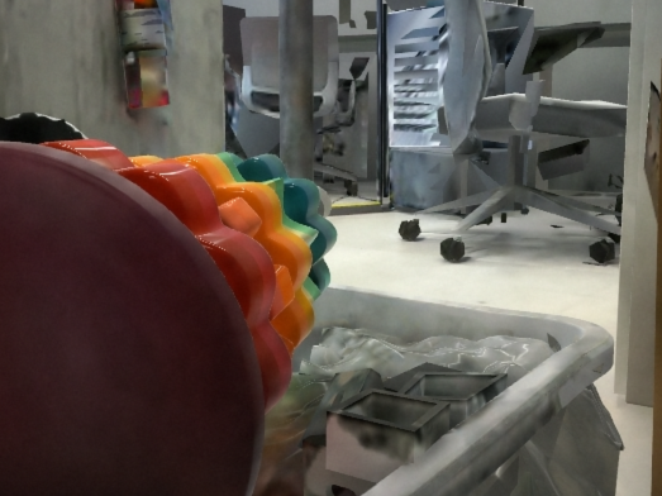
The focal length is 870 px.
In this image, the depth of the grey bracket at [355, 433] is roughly 309 mm.
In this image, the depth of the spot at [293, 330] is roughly 357 mm.
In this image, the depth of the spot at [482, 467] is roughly 314 mm.
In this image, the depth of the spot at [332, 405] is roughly 377 mm.
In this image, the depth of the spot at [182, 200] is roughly 277 mm.
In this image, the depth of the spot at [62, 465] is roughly 238 mm.
